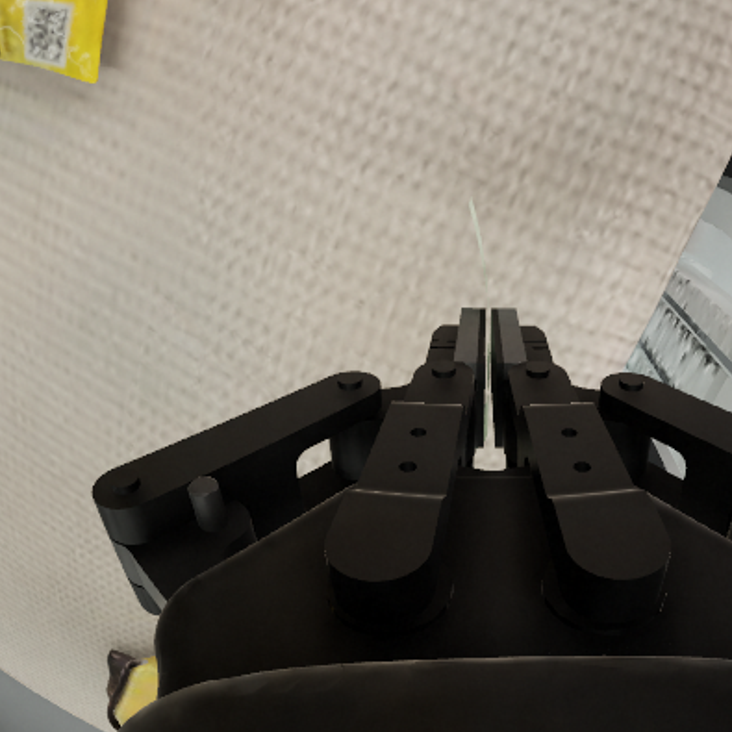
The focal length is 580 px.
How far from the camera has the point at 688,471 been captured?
8.8 centimetres

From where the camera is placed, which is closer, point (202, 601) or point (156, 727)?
point (156, 727)

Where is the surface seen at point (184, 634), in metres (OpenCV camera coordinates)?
(-0.022, 0.032, 0.061)

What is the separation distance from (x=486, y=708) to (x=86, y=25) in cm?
27.1

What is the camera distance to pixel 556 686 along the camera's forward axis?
2.6 cm

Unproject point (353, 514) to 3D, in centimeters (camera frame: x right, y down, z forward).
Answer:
(-0.2, 1.8, 6.8)

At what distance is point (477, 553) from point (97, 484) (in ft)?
0.193

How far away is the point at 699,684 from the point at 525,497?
55 mm

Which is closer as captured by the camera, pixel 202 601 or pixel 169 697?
pixel 169 697

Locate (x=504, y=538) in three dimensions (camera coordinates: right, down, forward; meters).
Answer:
(0.017, 0.023, 0.073)

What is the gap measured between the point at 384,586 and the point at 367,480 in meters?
0.021

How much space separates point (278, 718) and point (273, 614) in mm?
38

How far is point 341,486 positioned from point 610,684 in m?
0.092

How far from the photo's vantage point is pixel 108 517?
8.2 centimetres

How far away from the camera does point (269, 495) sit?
0.325ft

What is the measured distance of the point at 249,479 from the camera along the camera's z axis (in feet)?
0.312

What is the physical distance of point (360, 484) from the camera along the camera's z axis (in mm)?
77

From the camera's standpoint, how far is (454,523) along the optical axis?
7.7 cm

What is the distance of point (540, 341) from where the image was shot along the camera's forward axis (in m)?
0.138

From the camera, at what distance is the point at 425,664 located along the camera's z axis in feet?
0.100
